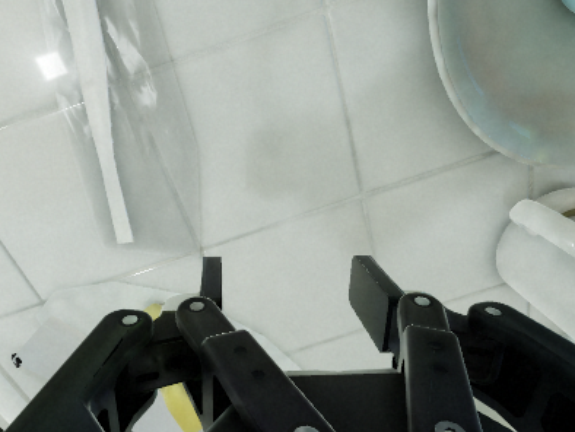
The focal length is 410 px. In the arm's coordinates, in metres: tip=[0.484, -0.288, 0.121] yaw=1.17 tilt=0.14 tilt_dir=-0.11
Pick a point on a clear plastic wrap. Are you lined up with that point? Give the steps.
Clear plastic wrap: at (148, 187)
Going straight down, the gripper lands at: (255, 191)
Error right in the image: about -0.064 m
Error up in the image: about 0.004 m
Image right, in the arm's axes = (cos(yaw), sin(yaw)) = (cos(1.17), sin(1.17)) = (0.390, 0.921)
Image up, in the arm's axes = (-sin(yaw), cos(yaw)) = (-0.921, 0.390)
Move = error right * image right + error up * image up = -0.064 * (0.390, 0.921) + 0.004 * (-0.921, 0.390) = (-0.029, -0.057) m
New position = tip + move = (0.484, -0.288) + (-0.029, -0.057) = (0.455, -0.345) m
Length of the move = sqrt((-0.029)^2 + (-0.057)^2) = 0.064 m
Lined up (within 0.02 m)? 0.064 >= 0.02, so no
